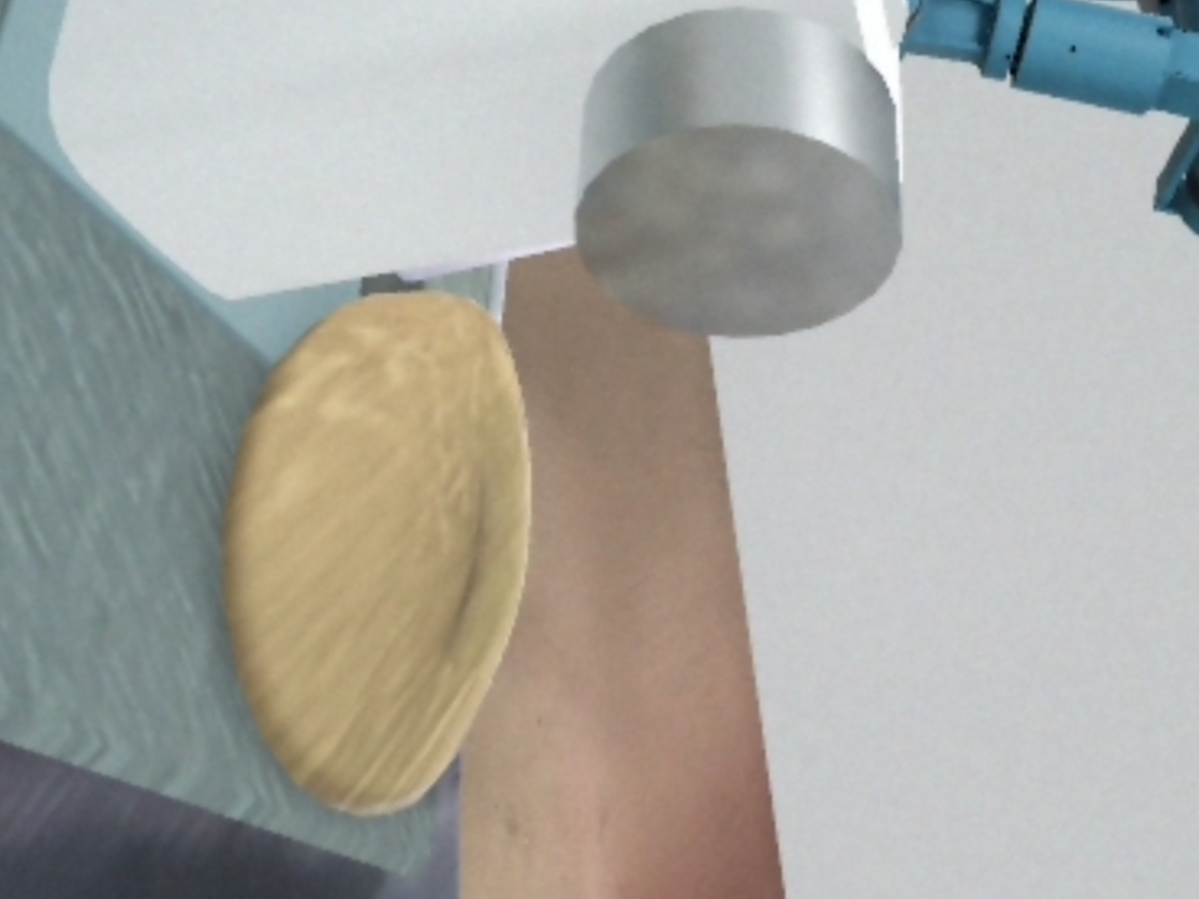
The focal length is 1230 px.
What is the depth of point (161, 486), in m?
0.402
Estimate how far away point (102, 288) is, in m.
0.385
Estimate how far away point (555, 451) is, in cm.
282.7
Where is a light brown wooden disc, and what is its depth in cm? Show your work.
Position in the image: (353, 600)
Edges: (376, 293), (376, 814)
Size in pixels = 814 - 293 = 521 px
Actual size ~ 20.9 cm
Depth = focal length * actual size / size in pixels = 1230 * 20.9 / 521 = 49.3 cm
